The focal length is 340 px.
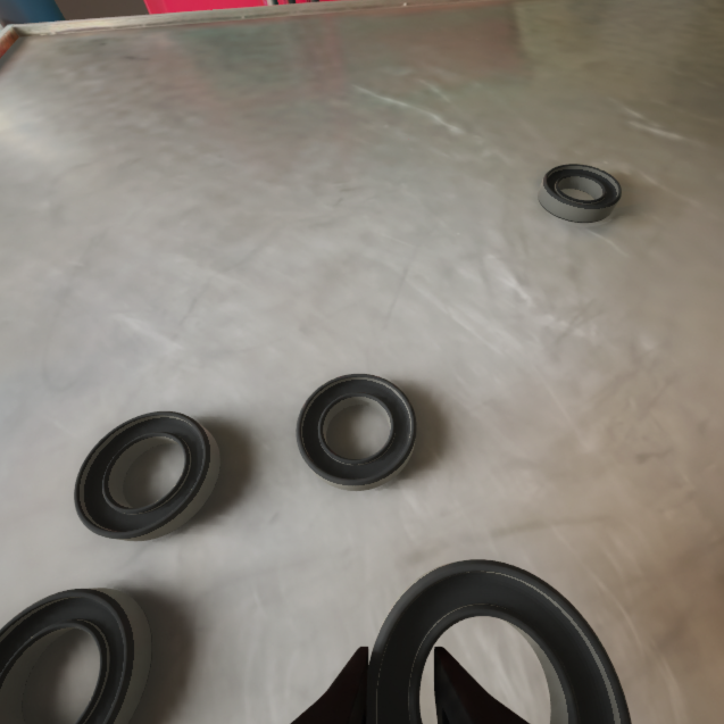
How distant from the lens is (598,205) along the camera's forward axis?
30.9cm

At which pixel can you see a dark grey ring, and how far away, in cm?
(311, 431), 21.0 cm

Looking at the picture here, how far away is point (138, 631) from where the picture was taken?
0.520 feet

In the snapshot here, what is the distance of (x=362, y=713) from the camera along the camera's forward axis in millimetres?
75

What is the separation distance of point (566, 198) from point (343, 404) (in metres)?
0.297

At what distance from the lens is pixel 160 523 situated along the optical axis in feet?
0.593

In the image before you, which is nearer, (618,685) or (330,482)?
(618,685)

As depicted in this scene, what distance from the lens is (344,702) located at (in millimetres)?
64

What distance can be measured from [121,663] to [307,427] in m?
0.136

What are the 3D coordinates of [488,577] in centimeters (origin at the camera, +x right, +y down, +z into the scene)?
(4.3, 7.4, 10.4)

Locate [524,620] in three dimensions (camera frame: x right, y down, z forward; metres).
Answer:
(0.051, 0.082, 0.095)

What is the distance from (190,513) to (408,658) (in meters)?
0.147

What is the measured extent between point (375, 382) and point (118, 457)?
0.160 metres

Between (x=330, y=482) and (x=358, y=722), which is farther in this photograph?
(x=330, y=482)

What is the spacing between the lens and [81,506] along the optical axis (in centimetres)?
19.0

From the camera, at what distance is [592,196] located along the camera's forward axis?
34.4 centimetres

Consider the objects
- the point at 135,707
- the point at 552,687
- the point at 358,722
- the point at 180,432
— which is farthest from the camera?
the point at 180,432

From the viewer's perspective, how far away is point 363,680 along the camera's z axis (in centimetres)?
7.7
